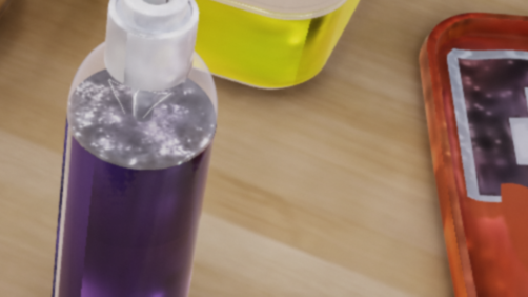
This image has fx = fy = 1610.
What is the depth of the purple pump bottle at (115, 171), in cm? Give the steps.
Physical size ~ 4.7 cm
Endpoints: (62, 167), (207, 179)
Size in pixels = sqrt((207 - 62)**2 + (179 - 167)**2) = 145 px
Distance = focal length * physical size / size in pixels = 1610 * 4.7 / 145 = 52.2 cm
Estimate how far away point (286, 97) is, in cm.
72.0
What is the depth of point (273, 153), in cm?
69.1
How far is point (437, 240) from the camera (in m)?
0.664
